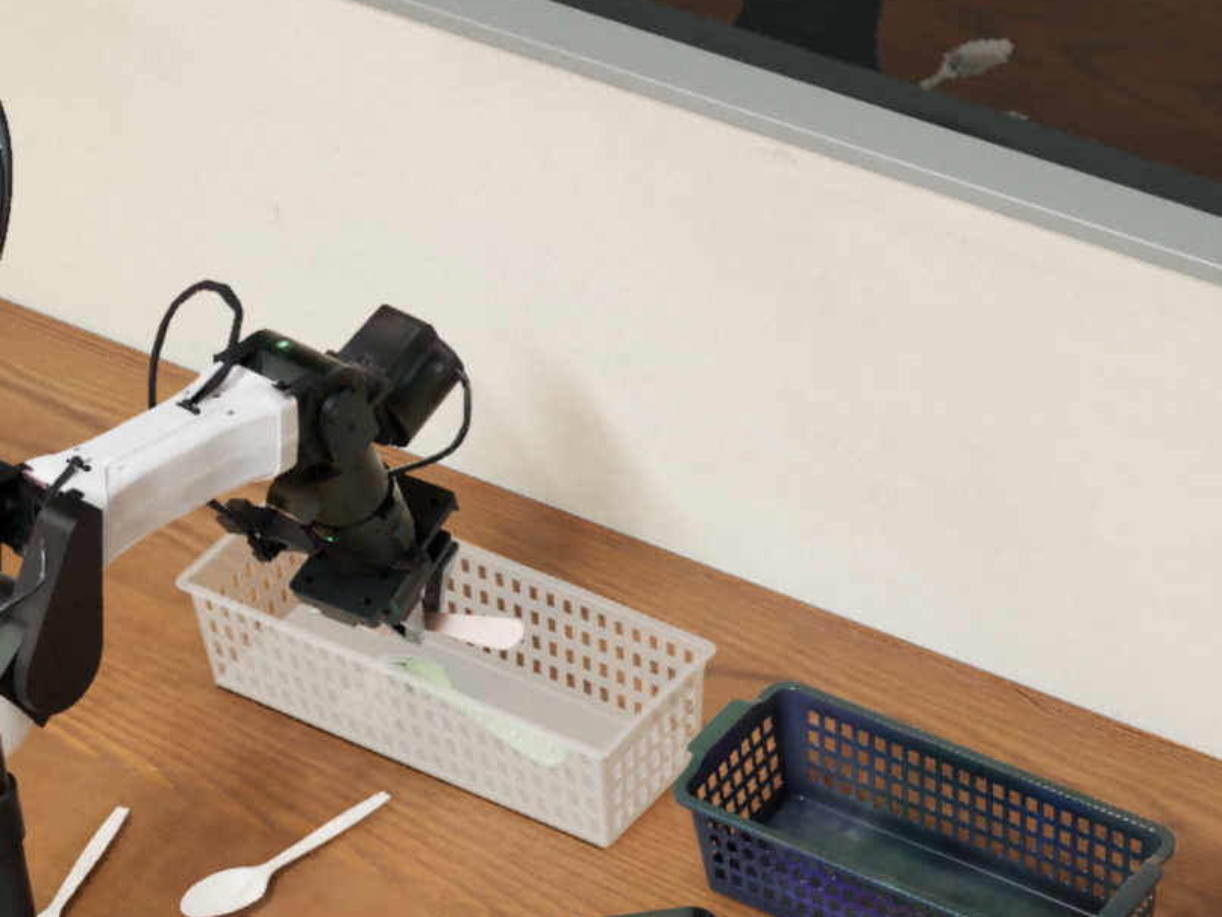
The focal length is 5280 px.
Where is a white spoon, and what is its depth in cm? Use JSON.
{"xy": [225, 887], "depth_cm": 326.6}
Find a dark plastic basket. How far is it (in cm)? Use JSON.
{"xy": [871, 851], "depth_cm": 327.7}
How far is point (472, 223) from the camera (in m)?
3.417
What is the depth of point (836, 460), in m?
3.365
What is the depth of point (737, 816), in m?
3.180
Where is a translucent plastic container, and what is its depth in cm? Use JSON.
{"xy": [308, 676], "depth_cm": 334.6}
